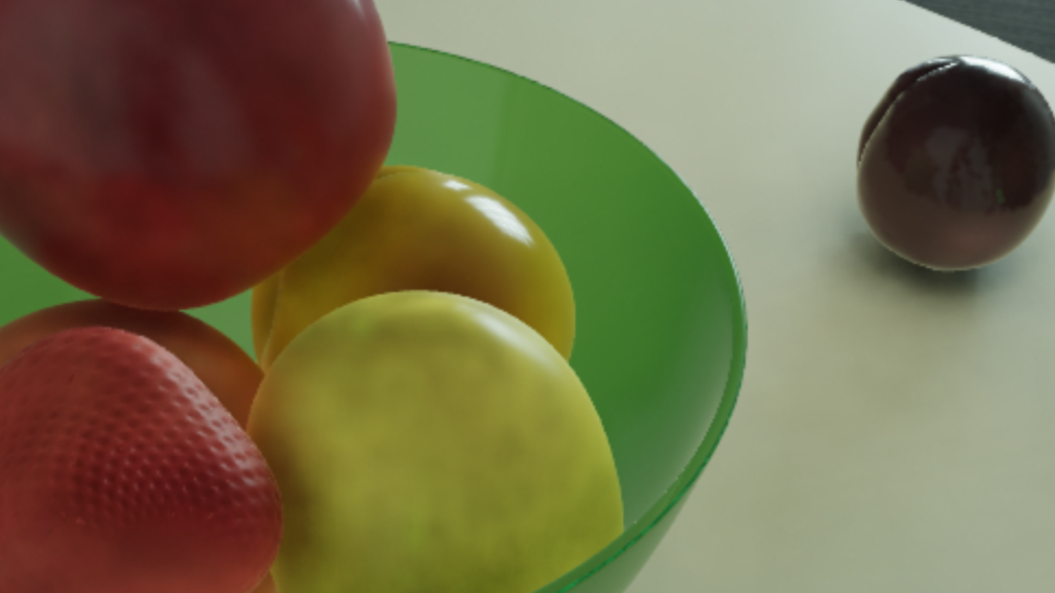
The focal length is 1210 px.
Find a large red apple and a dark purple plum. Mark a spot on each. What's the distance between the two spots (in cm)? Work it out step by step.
Large red apple: at (118, 49), depth ≈ 16.6 cm
Dark purple plum: at (936, 164), depth ≈ 30.2 cm
Difference in the image plane ≈ 17.2 cm
Depth difference = 30.2 - 16.6 = 13.6 cm
Distance = sqrt(difference in the image plane^2 + depth difference^2) = sqrt(17.2^2 + 13.6^2) = 21.9 cm
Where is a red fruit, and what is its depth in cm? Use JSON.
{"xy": [107, 452], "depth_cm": 13.9}
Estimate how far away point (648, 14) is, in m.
0.440
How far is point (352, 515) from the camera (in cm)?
15.1
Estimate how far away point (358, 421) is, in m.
0.153
